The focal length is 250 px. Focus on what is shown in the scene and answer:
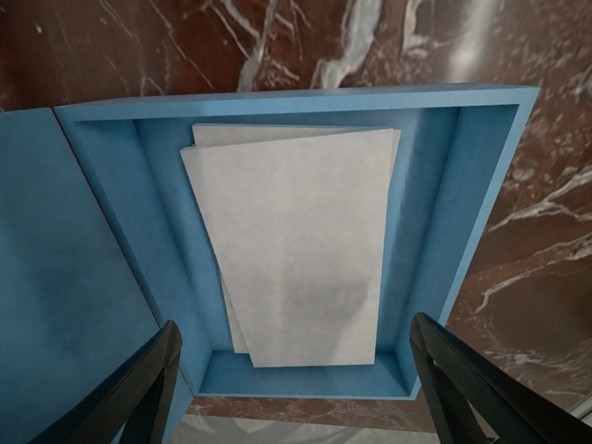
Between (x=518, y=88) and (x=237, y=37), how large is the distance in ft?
0.292

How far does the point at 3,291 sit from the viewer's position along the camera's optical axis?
0.224 feet

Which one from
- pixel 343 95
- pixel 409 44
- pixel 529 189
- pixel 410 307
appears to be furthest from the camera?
pixel 410 307

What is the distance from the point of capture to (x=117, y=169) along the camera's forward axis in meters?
0.092

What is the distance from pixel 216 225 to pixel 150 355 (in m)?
0.051

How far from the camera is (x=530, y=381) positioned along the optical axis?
196 mm

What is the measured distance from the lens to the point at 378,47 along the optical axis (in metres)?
0.091

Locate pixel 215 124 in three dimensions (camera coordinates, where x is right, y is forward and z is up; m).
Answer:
(-0.030, 0.094, 0.036)

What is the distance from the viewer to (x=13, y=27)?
0.091 metres

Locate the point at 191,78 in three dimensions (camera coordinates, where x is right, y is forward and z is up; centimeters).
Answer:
(-4.1, 9.8, 5.6)

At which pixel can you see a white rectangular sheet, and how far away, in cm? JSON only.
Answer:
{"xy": [316, 191], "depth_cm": 9.8}

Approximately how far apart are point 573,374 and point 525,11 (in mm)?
249

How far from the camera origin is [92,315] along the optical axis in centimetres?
9.1

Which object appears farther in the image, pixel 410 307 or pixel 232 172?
pixel 410 307

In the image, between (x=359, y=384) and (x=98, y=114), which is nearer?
(x=98, y=114)

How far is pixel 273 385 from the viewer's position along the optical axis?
15.8 centimetres

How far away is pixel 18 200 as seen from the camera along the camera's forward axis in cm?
6.8

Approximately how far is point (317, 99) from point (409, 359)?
152 millimetres
